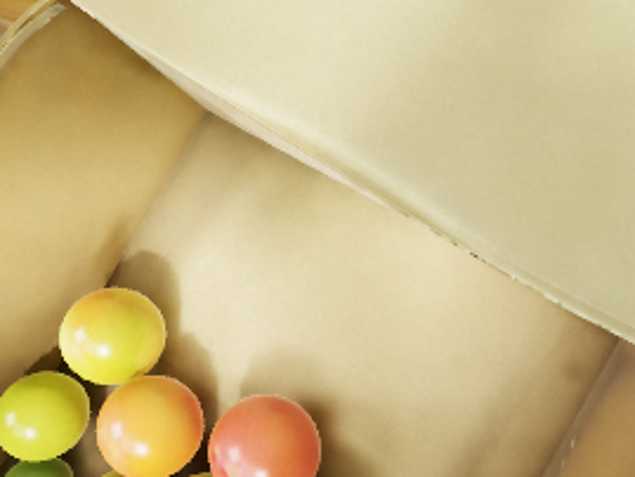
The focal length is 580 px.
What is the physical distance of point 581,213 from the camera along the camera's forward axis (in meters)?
0.161

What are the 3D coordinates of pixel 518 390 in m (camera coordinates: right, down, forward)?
(0.099, 0.074, 0.260)

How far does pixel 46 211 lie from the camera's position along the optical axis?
30.4cm

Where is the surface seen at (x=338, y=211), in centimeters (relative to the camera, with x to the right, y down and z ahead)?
(1.7, -1.3, 31.3)

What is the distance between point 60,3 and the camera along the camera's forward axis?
25.0 cm

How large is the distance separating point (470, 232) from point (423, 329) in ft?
0.410

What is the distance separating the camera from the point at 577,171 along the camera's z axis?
16.8cm

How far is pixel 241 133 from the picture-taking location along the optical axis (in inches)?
13.57

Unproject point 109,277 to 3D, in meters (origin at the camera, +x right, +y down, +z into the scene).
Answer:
(-0.110, 0.024, 0.359)

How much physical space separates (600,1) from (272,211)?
19.3cm

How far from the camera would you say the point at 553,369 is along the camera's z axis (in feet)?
0.839

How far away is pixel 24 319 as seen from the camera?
32.8cm

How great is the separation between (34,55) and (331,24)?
0.120 m

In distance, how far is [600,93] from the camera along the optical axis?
179mm

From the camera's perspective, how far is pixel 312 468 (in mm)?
264
